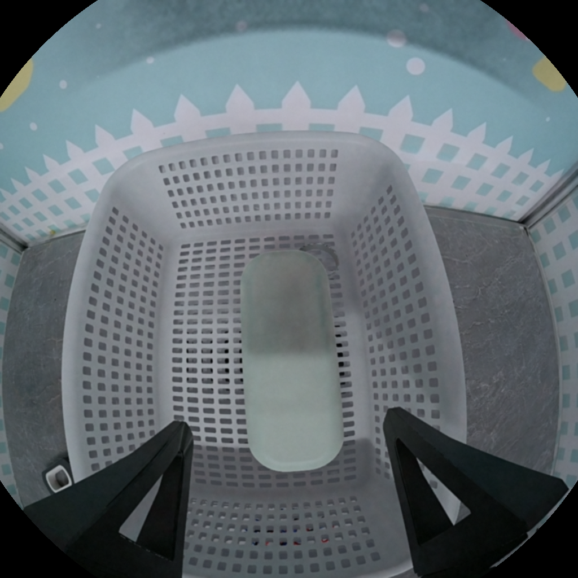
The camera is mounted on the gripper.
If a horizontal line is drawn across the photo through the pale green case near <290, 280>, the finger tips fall below it.
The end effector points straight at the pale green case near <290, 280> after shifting 8 mm to the right and 32 mm up.
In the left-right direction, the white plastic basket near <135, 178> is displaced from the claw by 137 mm to the left.
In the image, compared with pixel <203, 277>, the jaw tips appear lower.
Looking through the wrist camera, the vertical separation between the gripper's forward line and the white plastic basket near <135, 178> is 129 mm up.
